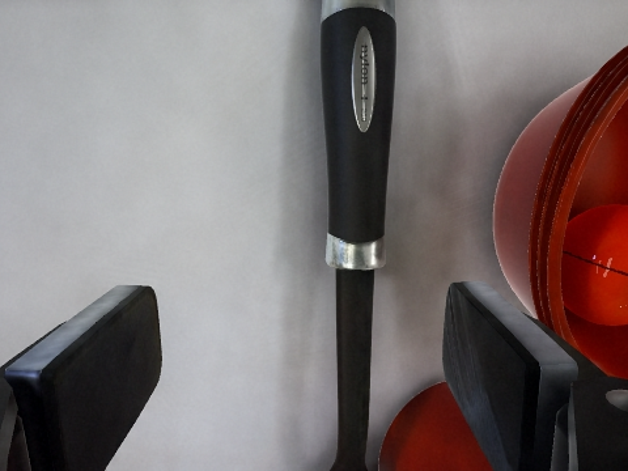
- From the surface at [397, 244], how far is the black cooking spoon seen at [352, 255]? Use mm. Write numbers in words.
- Fifty-one millimetres.
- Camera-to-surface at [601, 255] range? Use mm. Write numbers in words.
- Two hundred five millimetres.
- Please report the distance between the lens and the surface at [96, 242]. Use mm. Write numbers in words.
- One hundred seventy-two millimetres.
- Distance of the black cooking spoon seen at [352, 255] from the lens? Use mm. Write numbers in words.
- One hundred seventy-nine millimetres.
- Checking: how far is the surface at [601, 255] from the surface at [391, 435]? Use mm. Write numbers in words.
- One hundred thirty-one millimetres.
